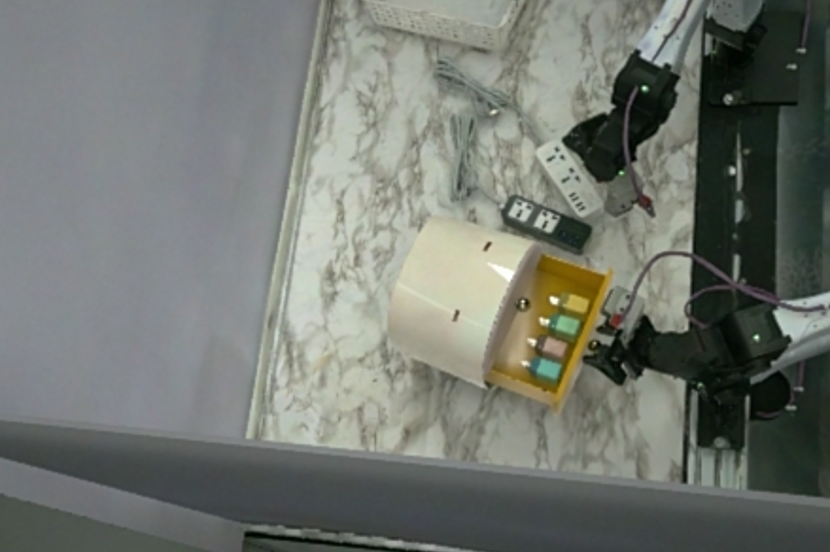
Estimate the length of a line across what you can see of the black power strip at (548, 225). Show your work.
Real span ≈ 17.7 cm
Edge pixels: (499, 205), (589, 242)
Apparent span = √((589 − 499)² + (242 − 205)²) = 97 px
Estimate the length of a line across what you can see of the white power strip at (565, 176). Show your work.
Real span ≈ 16.8 cm
Edge pixels: (541, 143), (595, 218)
Apparent span = √((595 − 541)² + (218 − 143)²) = 92 px
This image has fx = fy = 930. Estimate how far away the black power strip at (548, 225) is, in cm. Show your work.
Depth = focal length × real span / apparent span = 930 × 17.7 / 97 = 169.7 cm
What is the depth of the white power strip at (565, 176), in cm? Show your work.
Depth = focal length × real span / apparent span = 930 × 16.8 / 92 = 169.8 cm
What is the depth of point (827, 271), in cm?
150.3
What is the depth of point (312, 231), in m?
1.724
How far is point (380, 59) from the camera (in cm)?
180.2
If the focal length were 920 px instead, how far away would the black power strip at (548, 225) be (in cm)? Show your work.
Depth = focal length × real span / apparent span = 920 × 17.7 / 97 = 167.9 cm
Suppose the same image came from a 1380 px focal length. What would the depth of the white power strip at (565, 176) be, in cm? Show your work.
Depth = focal length × real span / apparent span = 1380 × 16.8 / 92 = 252.0 cm
